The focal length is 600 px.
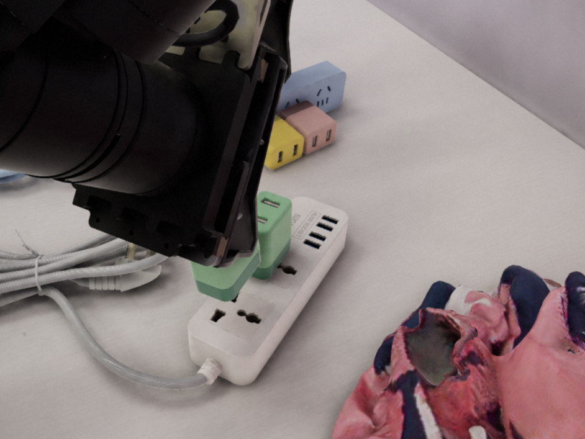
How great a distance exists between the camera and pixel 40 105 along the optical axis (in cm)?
17.2

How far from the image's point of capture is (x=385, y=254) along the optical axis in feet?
1.594

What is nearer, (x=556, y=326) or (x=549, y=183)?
(x=556, y=326)

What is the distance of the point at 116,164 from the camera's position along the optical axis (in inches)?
8.46

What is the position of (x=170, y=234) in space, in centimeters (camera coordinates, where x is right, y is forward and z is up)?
(-5.4, 26.6, -0.7)

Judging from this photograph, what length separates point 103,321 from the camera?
422 millimetres

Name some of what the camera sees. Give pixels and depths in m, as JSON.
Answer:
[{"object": "bundled grey cable", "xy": [37, 266], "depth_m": 0.419}]

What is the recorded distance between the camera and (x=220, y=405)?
1.243ft

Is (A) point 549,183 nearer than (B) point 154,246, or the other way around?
(B) point 154,246

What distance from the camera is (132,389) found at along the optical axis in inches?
15.12

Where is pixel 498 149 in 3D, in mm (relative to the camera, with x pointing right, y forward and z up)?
(207, 605, 70)

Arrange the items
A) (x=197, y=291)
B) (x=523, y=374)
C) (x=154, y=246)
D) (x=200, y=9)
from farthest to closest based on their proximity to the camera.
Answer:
(x=197, y=291)
(x=523, y=374)
(x=154, y=246)
(x=200, y=9)

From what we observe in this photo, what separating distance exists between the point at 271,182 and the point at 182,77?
0.983ft

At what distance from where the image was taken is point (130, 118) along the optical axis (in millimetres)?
207

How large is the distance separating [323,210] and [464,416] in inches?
7.57

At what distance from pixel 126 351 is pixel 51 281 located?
7.3 cm

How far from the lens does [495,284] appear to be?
0.468 meters

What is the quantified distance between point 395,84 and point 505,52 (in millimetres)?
149
